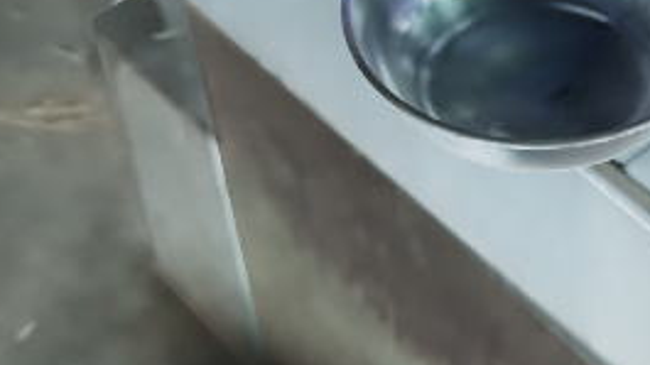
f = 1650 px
[INFO] the metal bowl at (x=585, y=55) depth: 936 mm
[INFO] closer to camera (point (x=271, y=74) vs point (x=631, y=35)): point (x=631, y=35)
[INFO] estimated depth of point (x=388, y=118): 1063 mm
[INFO] point (x=638, y=104) → the metal bowl at (x=585, y=55) length: 47 mm
[INFO] camera range gap point (x=391, y=143) over point (x=638, y=104): 172 mm
[INFO] point (x=594, y=104) depth: 912 mm
